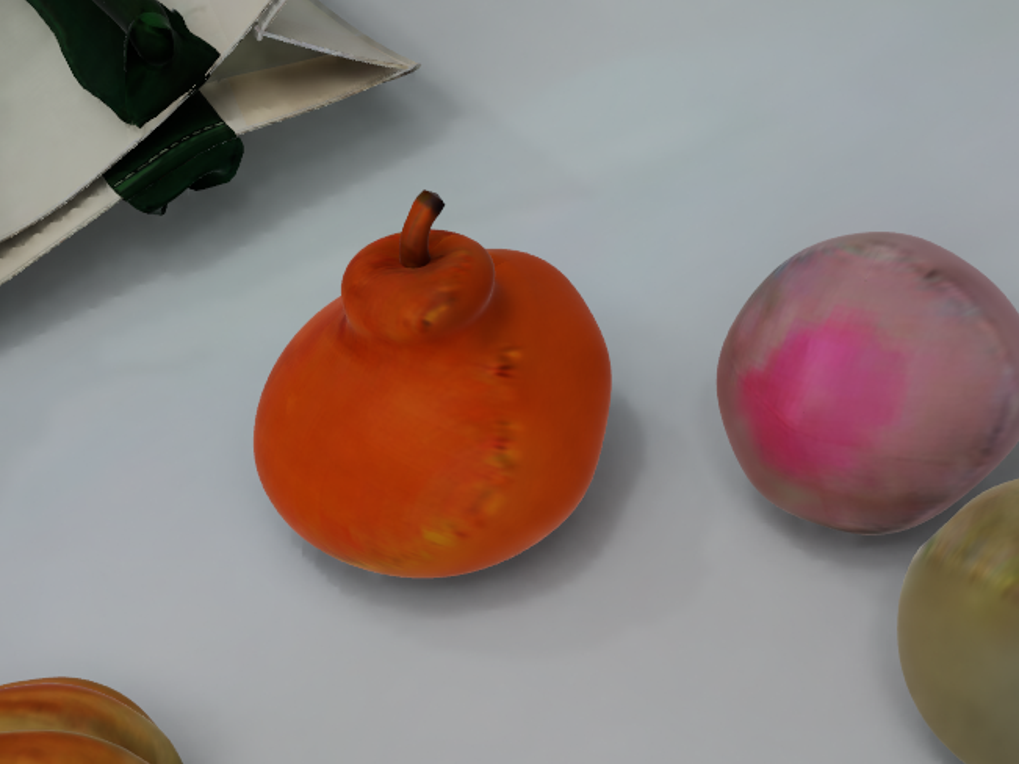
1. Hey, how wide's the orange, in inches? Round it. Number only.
3
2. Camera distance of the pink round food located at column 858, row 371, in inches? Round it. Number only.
16
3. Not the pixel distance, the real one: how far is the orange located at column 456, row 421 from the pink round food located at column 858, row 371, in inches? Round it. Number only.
4
